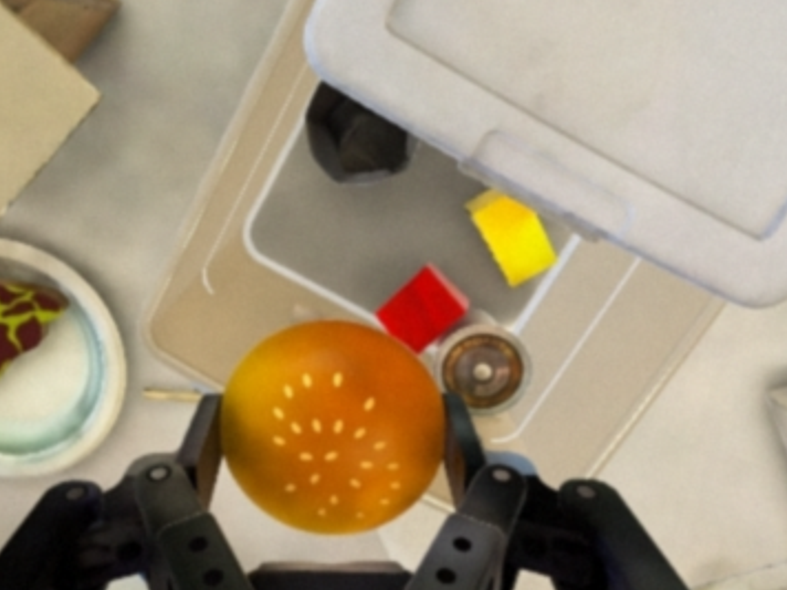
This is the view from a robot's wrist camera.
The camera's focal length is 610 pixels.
Q: Can the hand, opened 50 mm, get around the toy bun @ column 319, row 440? (Y/N)
A: N
Q: what is distance of the toy bun @ column 319, row 440 to the camera
A: Its depth is about 176 mm.
Q: For this image, determine the depth of the red block @ column 432, row 312.
A: About 322 mm.
